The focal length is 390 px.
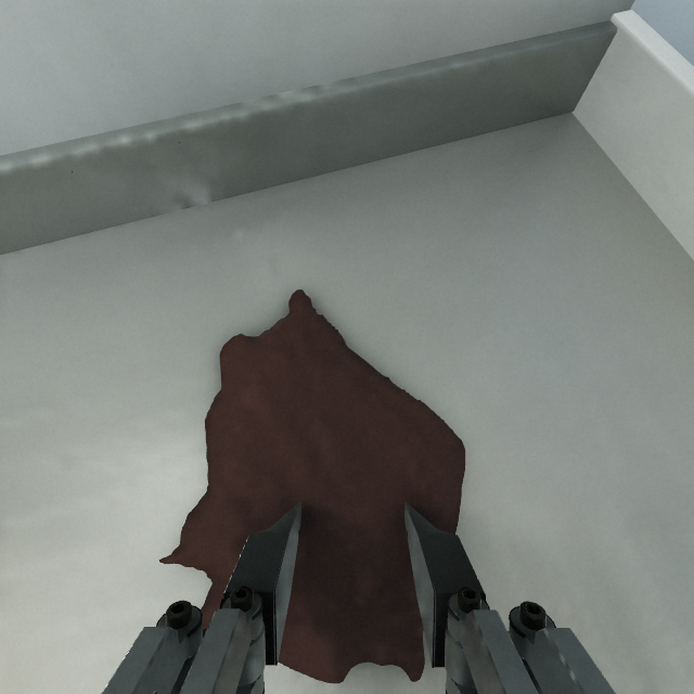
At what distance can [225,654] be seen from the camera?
0.229ft

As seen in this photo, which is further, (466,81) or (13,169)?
(466,81)

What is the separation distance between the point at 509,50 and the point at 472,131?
0.045m

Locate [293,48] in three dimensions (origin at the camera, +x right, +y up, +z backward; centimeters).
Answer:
(-2.5, 13.8, -18.1)

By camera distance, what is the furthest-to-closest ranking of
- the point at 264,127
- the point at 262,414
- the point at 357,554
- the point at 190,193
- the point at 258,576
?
the point at 190,193 → the point at 264,127 → the point at 262,414 → the point at 357,554 → the point at 258,576

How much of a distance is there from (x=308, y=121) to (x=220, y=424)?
0.522 ft

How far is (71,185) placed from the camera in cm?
19.5

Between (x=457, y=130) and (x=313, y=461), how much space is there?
213 millimetres

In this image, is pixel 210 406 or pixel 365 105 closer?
pixel 210 406

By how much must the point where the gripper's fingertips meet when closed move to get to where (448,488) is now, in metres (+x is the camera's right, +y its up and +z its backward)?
(0.040, 0.005, -0.007)

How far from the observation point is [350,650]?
142mm

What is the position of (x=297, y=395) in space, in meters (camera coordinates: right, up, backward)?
(-0.022, -0.021, -0.175)

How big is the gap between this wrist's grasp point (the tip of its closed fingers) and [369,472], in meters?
0.016

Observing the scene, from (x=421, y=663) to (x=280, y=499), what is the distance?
3.06 inches

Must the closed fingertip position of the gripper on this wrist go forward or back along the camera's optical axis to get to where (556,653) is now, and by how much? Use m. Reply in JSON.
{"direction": "back", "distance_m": 0.087}

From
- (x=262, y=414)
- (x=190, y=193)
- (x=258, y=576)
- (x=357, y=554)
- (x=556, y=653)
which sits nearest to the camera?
(x=556, y=653)

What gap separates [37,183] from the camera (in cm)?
18.9

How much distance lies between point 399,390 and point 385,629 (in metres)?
0.092

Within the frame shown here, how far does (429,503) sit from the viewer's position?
159 mm

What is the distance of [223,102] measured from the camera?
193 mm

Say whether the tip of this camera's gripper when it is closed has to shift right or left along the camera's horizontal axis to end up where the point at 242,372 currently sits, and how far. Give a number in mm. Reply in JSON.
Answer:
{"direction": "left", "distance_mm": 50}

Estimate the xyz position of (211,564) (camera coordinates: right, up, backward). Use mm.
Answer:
(-53, -86, -155)

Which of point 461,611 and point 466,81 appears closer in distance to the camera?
point 461,611

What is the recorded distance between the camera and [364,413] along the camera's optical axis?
172mm

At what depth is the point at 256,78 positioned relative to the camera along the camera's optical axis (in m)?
0.188

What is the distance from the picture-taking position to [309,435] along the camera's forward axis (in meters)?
0.170

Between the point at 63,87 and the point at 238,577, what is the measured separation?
20.3cm
